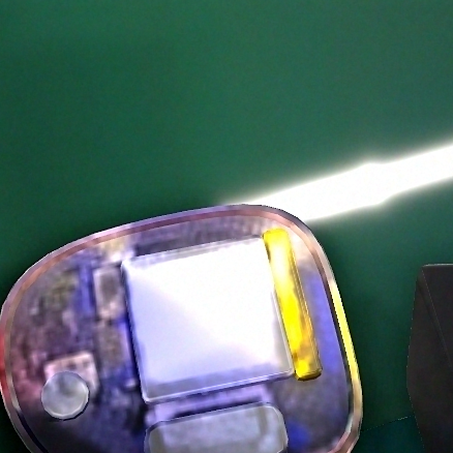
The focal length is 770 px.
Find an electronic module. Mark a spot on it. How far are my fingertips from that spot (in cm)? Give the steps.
Where the fingertips would meet: at (144, 325), depth ≈ 8.4 cm
Electronic module: at (170, 312), depth ≈ 9.4 cm
Ahead = object depth − fingertip depth = 9.4 − 8.4 = 1.0 cm
Right of the fingertips ≈ 0.3 cm
Down from the fingertips ≈ -0.1 cm
Total distance = √(ahead² + right² + down²) = √(1.0² + 0.3² + (-0.1)²) = 1.0 cm
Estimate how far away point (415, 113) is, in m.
0.113
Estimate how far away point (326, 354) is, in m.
0.093
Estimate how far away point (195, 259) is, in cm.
9.6
